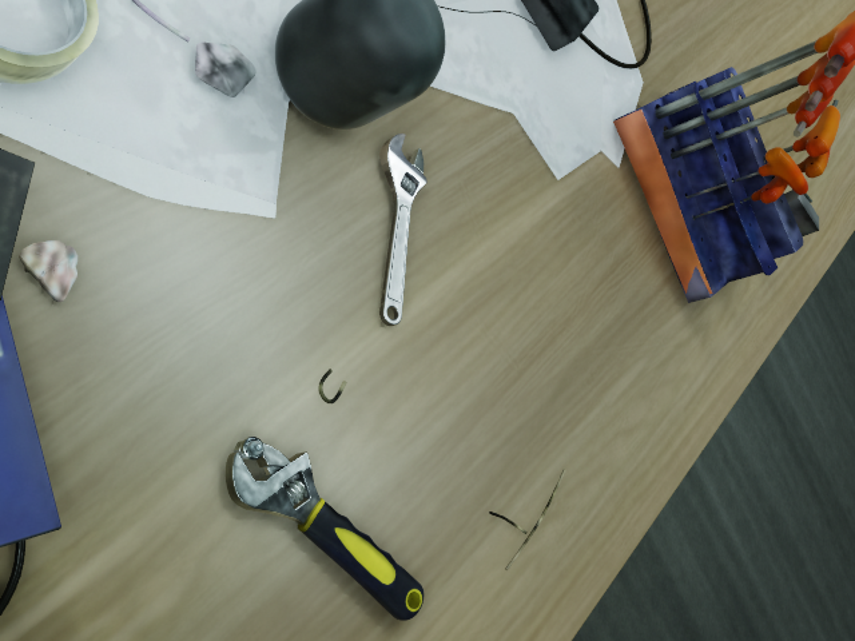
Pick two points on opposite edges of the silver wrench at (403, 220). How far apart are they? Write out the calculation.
True size ≈ 13.4 cm
Endpoints: (403, 133), (403, 305)
Apparent size = 305 - 133 = 172 px
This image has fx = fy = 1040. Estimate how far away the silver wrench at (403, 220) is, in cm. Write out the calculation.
Distance from the camera = focal length × true size / apparent size = 1040 × 13.4 / 172 = 81.0 cm
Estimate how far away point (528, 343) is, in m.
0.843
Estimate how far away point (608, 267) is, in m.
0.943
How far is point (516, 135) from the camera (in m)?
0.895
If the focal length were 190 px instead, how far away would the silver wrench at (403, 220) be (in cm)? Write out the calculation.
Distance from the camera = focal length × true size / apparent size = 190 × 13.4 / 172 = 14.8 cm
